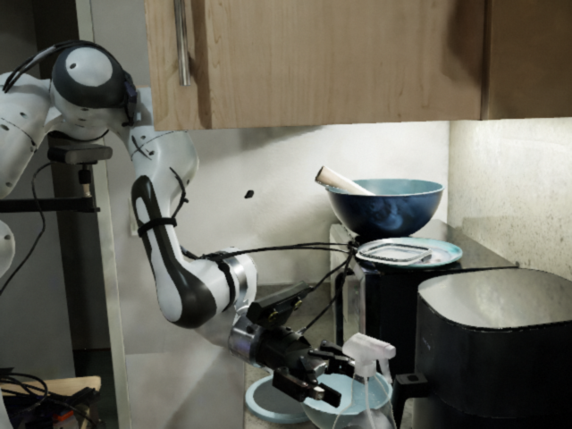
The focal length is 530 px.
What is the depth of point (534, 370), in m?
0.758
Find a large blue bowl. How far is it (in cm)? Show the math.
Location: (413, 205)
Edge pixels: (333, 210), (437, 206)
Apparent size = √((437 − 333)² + (210 − 206)²) = 104 px
True size ≈ 24.9 cm
Distance from the camera = focal length × true size ÷ apparent size = 530 × 24.9 ÷ 104 = 126.9 cm
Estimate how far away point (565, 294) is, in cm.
84.6
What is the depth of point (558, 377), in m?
0.763
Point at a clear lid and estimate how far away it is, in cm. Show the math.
Location: (381, 252)
Edge pixels: (362, 250), (431, 257)
Apparent size = √((431 − 362)² + (257 − 250)²) = 69 px
True size ≈ 14.3 cm
Distance from the camera = focal length × true size ÷ apparent size = 530 × 14.3 ÷ 69 = 109.8 cm
